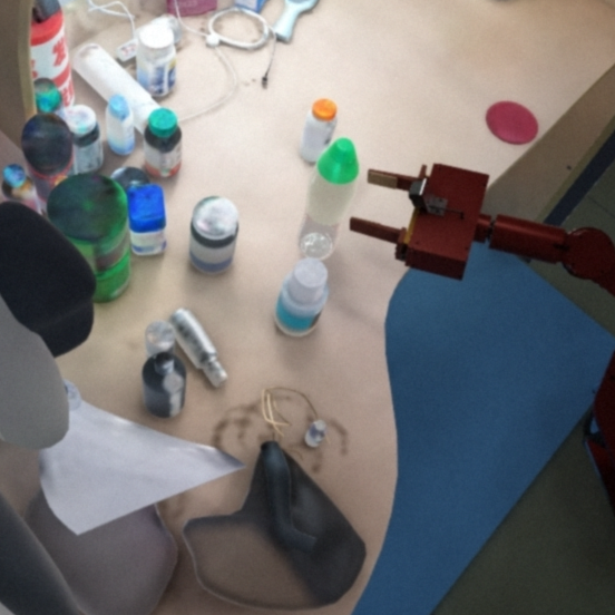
Could you estimate how far pixel (130, 146) is from the camera?
46 inches
Is the white bottle at (315, 136) at less than 20 inches from the camera? Answer yes or no.
no
What distance is pixel (445, 177) from the camera at?
40 inches
